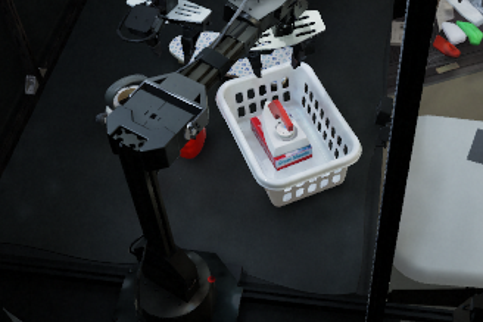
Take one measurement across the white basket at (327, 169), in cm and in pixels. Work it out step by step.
Real size ≈ 20.2 cm
Opposite edges: (243, 153), (335, 105)
Size in pixels = √((335 - 243)² + (153 - 105)²) = 104 px
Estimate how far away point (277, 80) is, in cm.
148.1
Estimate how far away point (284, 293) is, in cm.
124.3
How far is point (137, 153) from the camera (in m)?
0.897
